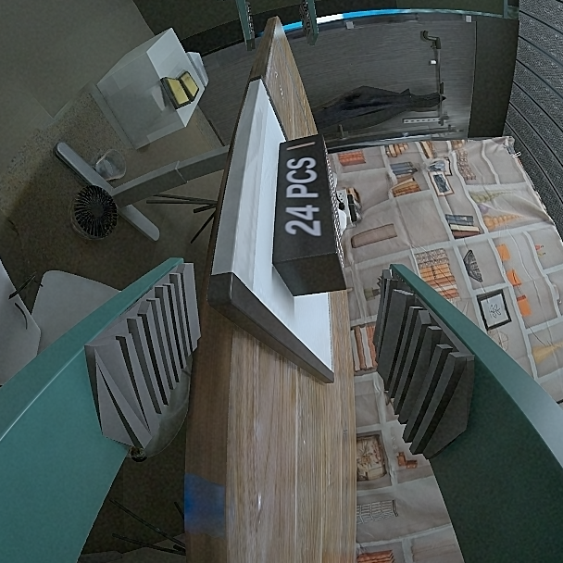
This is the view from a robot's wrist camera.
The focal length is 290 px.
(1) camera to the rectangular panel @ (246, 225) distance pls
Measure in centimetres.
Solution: I'd estimate 14 cm.
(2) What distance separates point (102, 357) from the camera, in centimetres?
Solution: Its depth is about 4 cm.
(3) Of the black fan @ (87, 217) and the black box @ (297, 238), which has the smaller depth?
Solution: The closer one is the black box.
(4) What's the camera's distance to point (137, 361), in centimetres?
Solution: It's 4 cm away.
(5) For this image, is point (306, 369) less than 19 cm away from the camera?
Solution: nope
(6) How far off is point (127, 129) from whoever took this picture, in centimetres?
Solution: Close to 110 cm.
